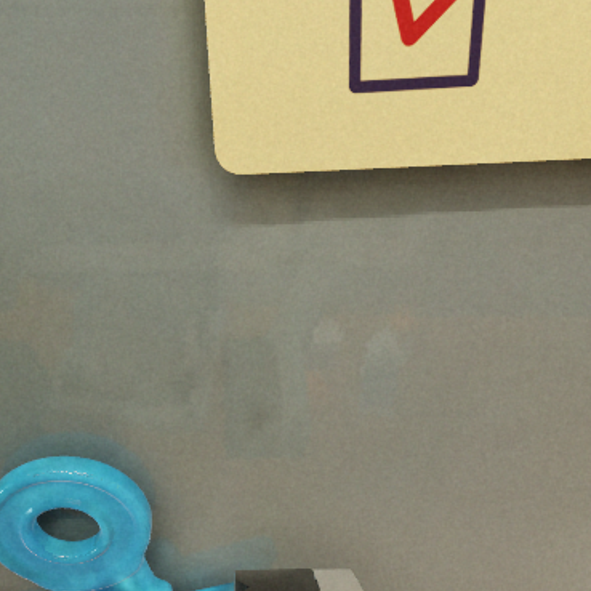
[request] In this image, is the surface at 236,498 over 7.6 in away from the camera?
[reply] Nope.
[request] camera to the surface at 247,412 distance pls
[reply] I'd say 3 in.
[request] How far does the surface at 16,314 lie from the point of view of this shot?
[reply] The camera is 3 in from the surface at 16,314.
[request] What's the camera's distance to the surface at 502,306?
[reply] It's 3 in away.
[request] The surface at 380,317 is how far from the camera?
[reply] 3 in from the camera.
